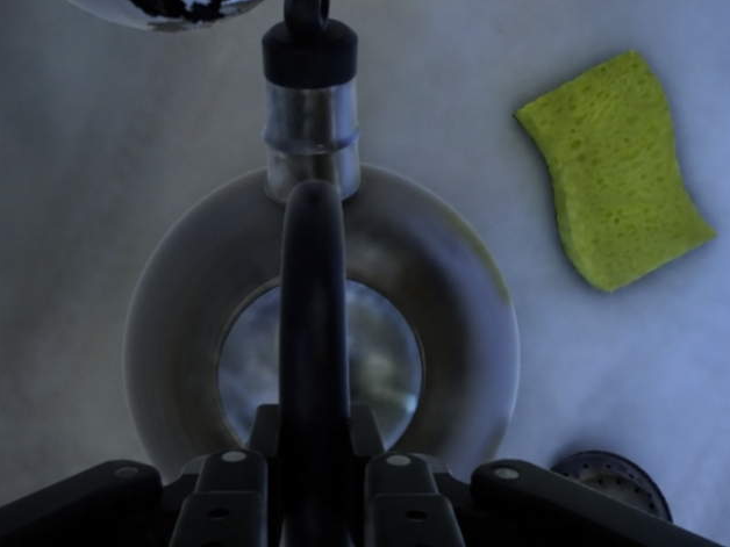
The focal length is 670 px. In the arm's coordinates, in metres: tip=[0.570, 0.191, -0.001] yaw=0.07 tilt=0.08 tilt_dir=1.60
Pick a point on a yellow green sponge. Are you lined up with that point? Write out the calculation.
Yellow green sponge: pixel (613, 245)
Spot straight below the gripper: (314, 404)
Error right in the picture ≈ 0.167 m
Error up in the picture ≈ 0.051 m
Picture right, in the arm's axes = (cos(yaw), sin(yaw)) = (cos(0.07), sin(0.07)) = (0.998, 0.070)
Picture up, in the arm's axes = (-sin(yaw), cos(yaw)) = (-0.070, 0.998)
Move = error right × picture right + error up × picture up = 0.167 × (0.998, 0.070) + 0.051 × (-0.070, 0.998) = (0.163, 0.063) m
Target = tip + move = (0.570, 0.191) + (0.163, 0.063) = (0.733, 0.254) m
Distance to move = √(0.163² + 0.063²) = 0.175 m
Lined up (within 0.02 m)? 0.175 ≥ 0.02, so no
